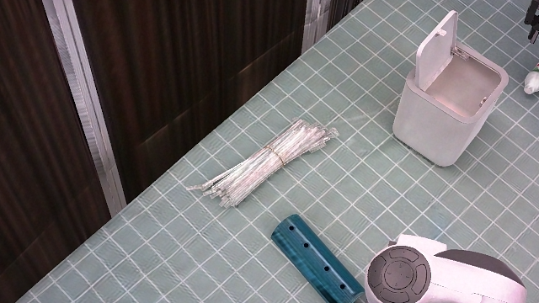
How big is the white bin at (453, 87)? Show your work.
True size: about 20.3 cm
Opposite edges: (410, 147), (474, 51)
Size in pixels = sqrt((474 - 410)^2 + (147 - 51)^2) = 115 px
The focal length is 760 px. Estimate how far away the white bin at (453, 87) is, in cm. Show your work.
Depth = focal length * true size / size in pixels = 760 * 20.3 / 115 = 134.2 cm
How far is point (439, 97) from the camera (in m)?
1.447
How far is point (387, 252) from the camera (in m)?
0.846
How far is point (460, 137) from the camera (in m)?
1.275
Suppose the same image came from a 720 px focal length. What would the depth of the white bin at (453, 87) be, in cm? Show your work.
Depth = focal length * true size / size in pixels = 720 * 20.3 / 115 = 127.1 cm
